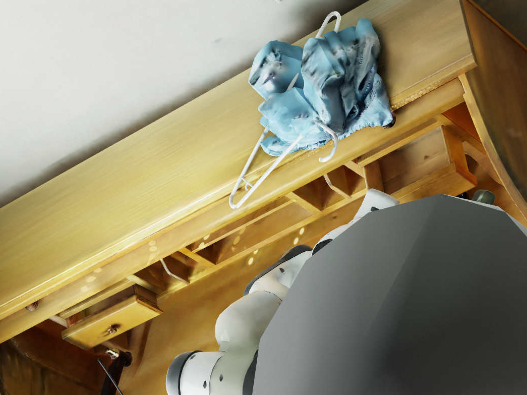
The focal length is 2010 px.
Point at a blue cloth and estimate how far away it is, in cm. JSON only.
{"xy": [331, 101], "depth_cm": 370.2}
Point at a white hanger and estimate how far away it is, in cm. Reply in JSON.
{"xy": [247, 164], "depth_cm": 385.6}
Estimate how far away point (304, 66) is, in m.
3.752
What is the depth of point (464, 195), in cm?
401.3
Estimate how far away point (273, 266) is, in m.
3.644
